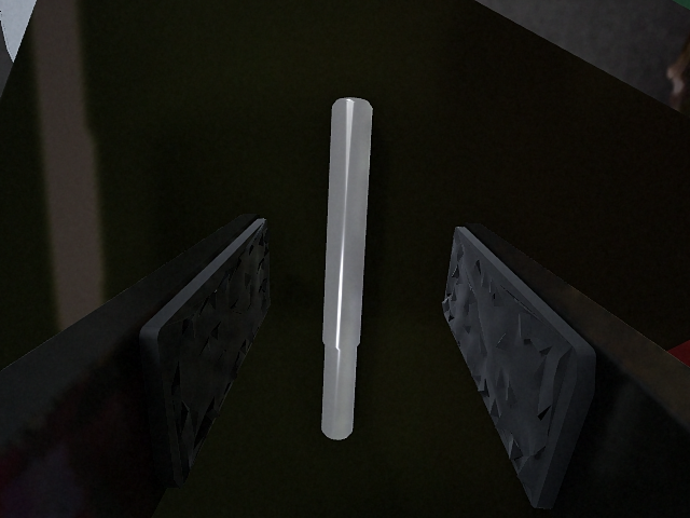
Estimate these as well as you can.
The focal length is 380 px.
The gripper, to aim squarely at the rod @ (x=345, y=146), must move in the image up.
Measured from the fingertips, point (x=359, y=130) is 3 cm away.
